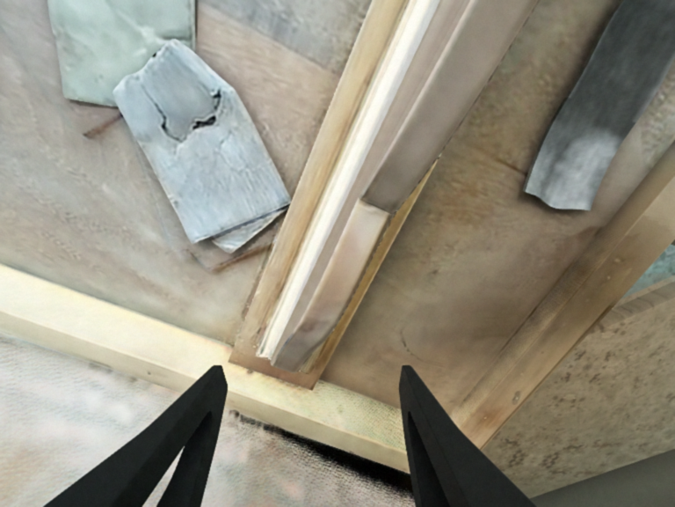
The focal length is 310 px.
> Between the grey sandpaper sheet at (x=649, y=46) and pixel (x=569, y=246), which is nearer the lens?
The grey sandpaper sheet at (x=649, y=46)
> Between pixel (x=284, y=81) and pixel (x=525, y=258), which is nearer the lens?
Pixel (x=284, y=81)
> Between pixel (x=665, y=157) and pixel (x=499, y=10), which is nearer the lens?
Pixel (x=499, y=10)
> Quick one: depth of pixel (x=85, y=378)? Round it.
0.20 meters
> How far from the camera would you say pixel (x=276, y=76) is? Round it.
0.18 meters
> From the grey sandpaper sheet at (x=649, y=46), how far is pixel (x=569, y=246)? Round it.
0.12 meters
